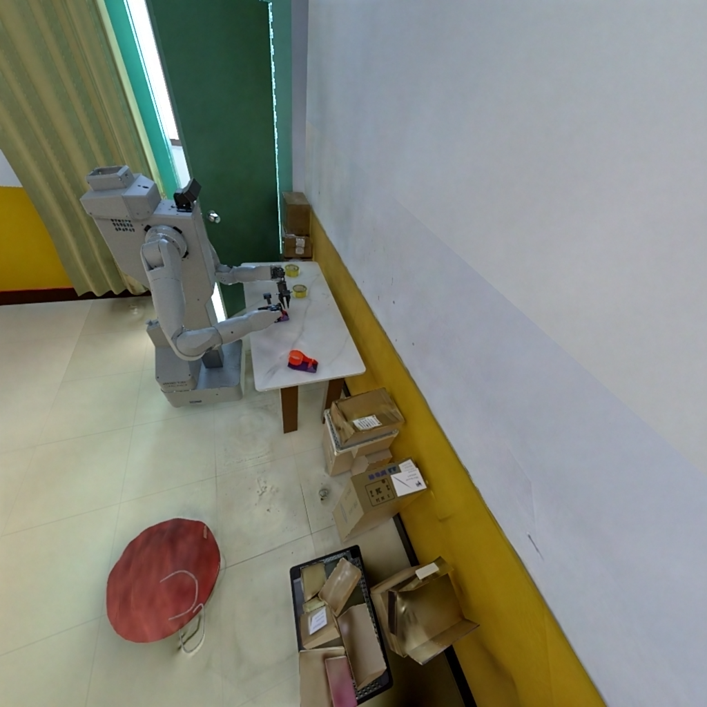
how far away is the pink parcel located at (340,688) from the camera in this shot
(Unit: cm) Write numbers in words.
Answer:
Ninety-seven centimetres.
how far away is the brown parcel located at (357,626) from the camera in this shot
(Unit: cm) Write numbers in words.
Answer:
One hundred thirteen centimetres.
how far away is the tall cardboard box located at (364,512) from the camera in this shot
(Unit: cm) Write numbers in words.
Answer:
One hundred twelve centimetres.
